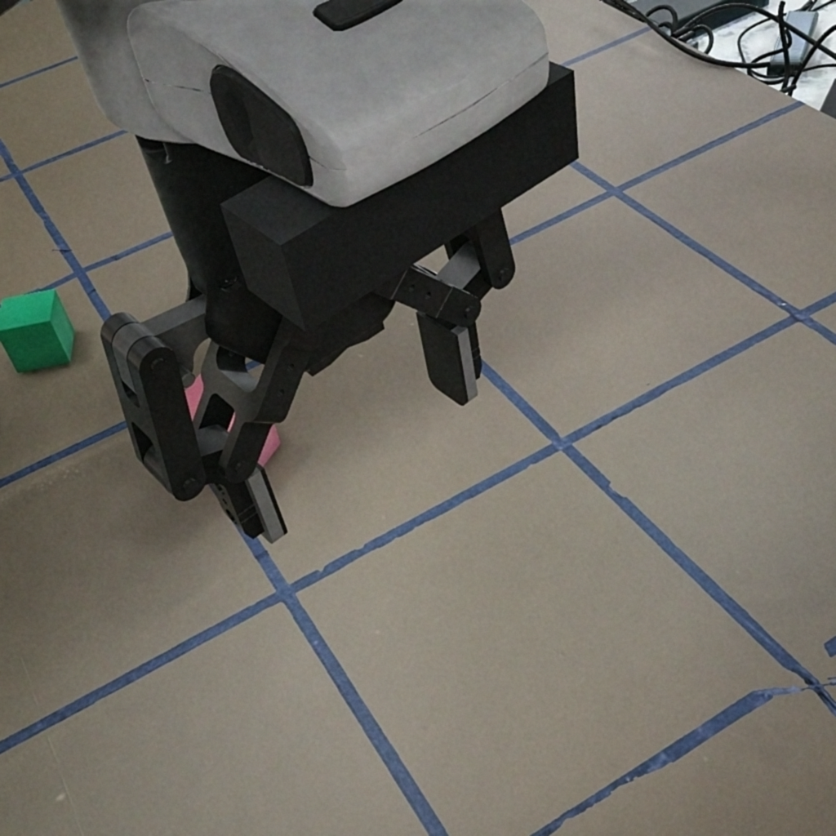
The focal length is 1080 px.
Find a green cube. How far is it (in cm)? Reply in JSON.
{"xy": [36, 335], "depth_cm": 95.7}
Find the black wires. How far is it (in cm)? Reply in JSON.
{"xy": [762, 64], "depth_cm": 118.3}
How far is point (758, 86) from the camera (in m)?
1.159
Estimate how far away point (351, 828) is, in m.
0.639
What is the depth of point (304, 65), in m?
0.230
